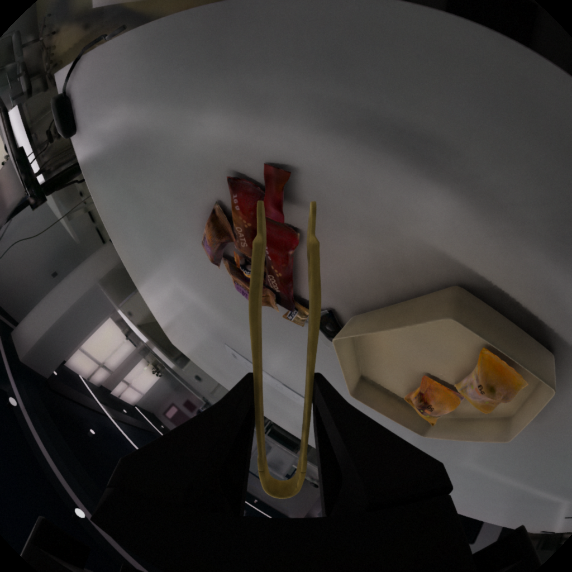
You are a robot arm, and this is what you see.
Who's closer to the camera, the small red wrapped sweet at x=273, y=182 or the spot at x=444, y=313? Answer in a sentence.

Between the small red wrapped sweet at x=273, y=182 and the spot at x=444, y=313, the lens is nearest to the spot at x=444, y=313.

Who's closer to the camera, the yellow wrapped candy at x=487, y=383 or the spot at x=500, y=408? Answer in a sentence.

Between the yellow wrapped candy at x=487, y=383 and the spot at x=500, y=408, the lens is nearest to the yellow wrapped candy at x=487, y=383.

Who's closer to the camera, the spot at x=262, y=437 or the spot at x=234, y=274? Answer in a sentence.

Between the spot at x=262, y=437 and the spot at x=234, y=274, the lens is nearest to the spot at x=262, y=437.

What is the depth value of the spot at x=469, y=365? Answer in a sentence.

The spot at x=469, y=365 lies at roughly 182 mm from the camera.

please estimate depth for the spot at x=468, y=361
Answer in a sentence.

In this image, the depth of the spot at x=468, y=361 is roughly 181 mm.

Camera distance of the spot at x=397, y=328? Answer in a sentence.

The depth of the spot at x=397, y=328 is 166 mm.

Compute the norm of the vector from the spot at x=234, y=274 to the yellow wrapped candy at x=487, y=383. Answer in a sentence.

The spot at x=234, y=274 and the yellow wrapped candy at x=487, y=383 sit about 272 mm from each other.

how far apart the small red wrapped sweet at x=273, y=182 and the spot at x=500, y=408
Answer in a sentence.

Taking depth into account, the small red wrapped sweet at x=273, y=182 and the spot at x=500, y=408 are 309 mm apart.

